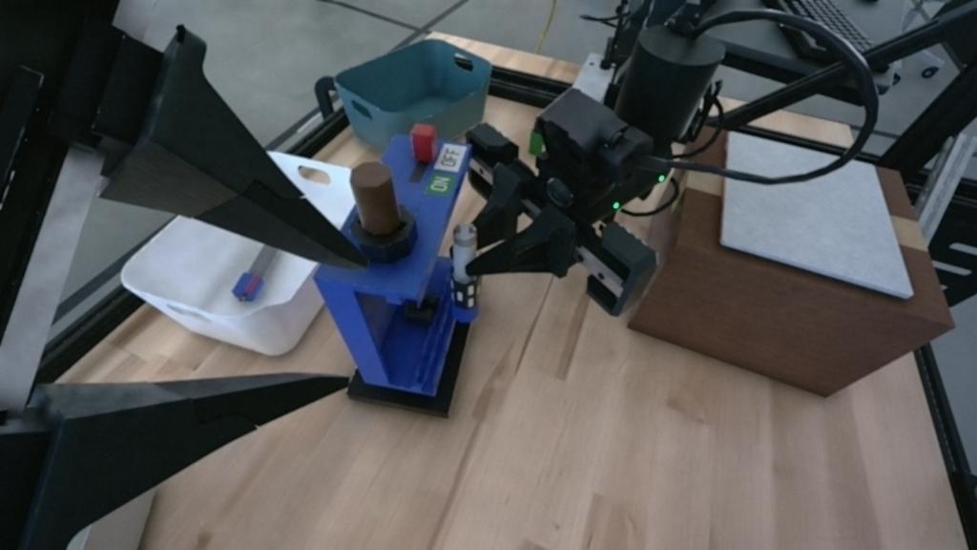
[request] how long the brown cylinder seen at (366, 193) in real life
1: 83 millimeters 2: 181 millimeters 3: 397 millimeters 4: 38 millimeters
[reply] 4: 38 millimeters
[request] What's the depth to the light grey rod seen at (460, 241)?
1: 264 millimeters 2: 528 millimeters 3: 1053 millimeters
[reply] 1: 264 millimeters
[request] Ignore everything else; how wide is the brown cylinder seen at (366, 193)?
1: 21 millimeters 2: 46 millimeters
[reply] 1: 21 millimeters
